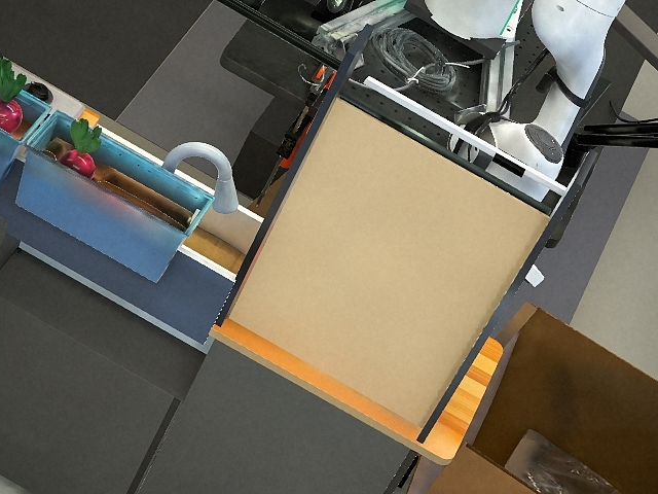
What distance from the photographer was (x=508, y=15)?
3.687 m

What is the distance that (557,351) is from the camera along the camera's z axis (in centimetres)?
394.9

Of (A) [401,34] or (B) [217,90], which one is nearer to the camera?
(A) [401,34]

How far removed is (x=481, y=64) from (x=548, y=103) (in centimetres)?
45.6

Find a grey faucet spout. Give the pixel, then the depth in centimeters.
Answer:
(223, 200), 327.1 centimeters

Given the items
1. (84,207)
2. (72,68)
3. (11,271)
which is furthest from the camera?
(72,68)

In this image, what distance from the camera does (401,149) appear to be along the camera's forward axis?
9.951ft

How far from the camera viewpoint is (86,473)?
356.1 cm

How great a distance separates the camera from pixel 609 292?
4.616 meters

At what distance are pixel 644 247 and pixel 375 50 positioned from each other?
4.241 ft

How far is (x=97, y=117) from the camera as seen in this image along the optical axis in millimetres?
3523

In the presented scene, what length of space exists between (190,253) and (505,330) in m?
0.789

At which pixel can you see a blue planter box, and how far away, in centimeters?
[138, 195], 322.3 centimeters

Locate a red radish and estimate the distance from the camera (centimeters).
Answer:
(78, 132), 316.0 centimeters

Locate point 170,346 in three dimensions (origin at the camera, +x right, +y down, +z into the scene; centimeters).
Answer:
(-24.2, 15.1, 347.3)

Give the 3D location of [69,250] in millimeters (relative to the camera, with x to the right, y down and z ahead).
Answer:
(-376, 5, 3311)

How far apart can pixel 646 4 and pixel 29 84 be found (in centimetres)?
119.9

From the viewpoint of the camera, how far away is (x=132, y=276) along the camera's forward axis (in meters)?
3.296

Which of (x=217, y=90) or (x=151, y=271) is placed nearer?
(x=151, y=271)

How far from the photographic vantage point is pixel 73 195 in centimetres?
320.0
